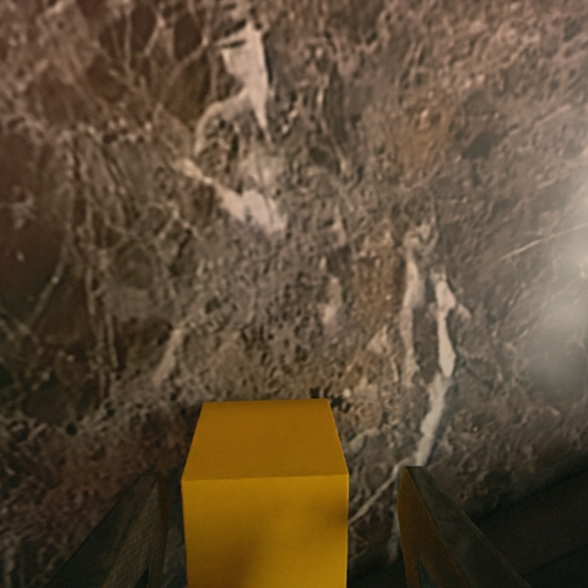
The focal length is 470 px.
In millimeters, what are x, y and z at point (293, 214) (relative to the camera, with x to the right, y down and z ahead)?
(0, -18, 107)

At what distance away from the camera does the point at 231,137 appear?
4.02 inches

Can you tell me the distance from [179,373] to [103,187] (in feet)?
0.156

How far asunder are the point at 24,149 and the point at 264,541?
0.096m

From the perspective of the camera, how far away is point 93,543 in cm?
7.6

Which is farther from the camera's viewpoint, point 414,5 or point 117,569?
point 414,5

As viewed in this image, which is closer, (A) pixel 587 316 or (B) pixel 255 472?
(B) pixel 255 472

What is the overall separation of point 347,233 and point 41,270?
72 millimetres

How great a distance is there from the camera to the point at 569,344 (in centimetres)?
12.0

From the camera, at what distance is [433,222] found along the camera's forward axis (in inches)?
4.32

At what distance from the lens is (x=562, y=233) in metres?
0.112

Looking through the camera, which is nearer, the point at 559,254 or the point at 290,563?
the point at 290,563

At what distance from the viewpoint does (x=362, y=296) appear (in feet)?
0.372

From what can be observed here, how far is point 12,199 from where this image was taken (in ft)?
0.337

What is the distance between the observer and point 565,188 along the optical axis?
10.9 centimetres

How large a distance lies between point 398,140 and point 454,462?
8.5 centimetres

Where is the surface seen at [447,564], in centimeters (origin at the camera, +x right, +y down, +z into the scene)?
(2.4, 4.2, 7.3)
